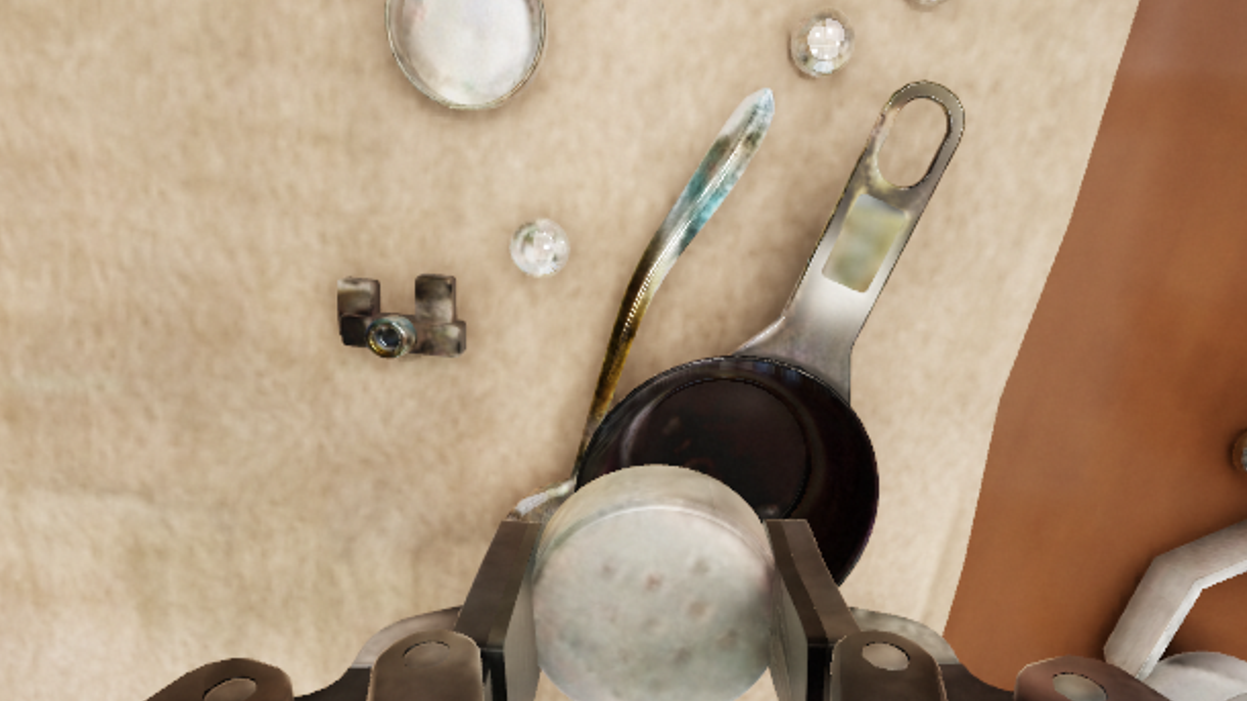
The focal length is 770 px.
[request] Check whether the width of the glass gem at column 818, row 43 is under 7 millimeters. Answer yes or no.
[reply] No.
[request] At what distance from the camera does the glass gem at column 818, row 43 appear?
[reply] Approx. 218 millimeters.
